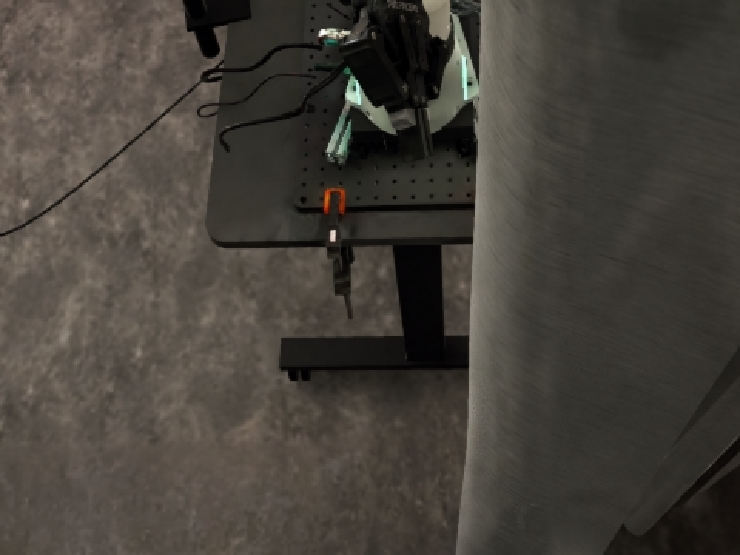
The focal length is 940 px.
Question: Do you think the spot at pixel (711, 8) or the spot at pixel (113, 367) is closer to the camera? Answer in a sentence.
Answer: Comparing how far the spot at pixel (711, 8) and the spot at pixel (113, 367) are from the camera, the nearer is the spot at pixel (711, 8).

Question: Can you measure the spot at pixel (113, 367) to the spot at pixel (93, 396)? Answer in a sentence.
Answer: The estimated distance from the spot at pixel (93, 396) to the spot at pixel (113, 367) is 0.08 meters.

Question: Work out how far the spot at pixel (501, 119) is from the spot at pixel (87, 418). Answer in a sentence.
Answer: A straight line from the spot at pixel (501, 119) to the spot at pixel (87, 418) would be 1.79 meters long.

